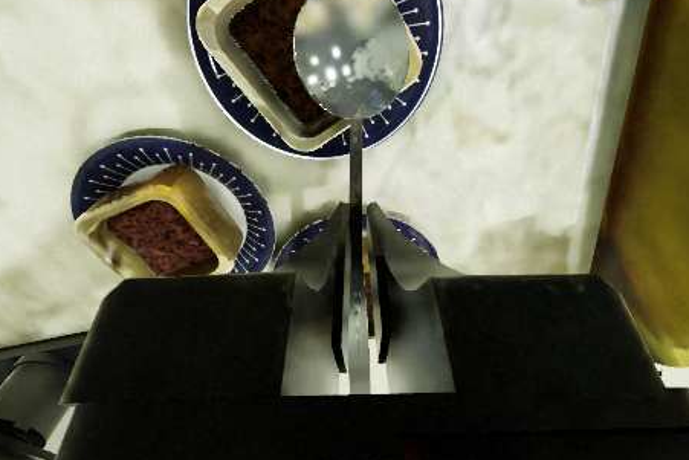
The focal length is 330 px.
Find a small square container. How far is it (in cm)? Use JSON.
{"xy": [177, 202], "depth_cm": 21.6}
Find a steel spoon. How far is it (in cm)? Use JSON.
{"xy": [344, 54], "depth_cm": 13.4}
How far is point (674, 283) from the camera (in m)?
0.23
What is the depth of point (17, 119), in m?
0.23
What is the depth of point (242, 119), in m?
0.22
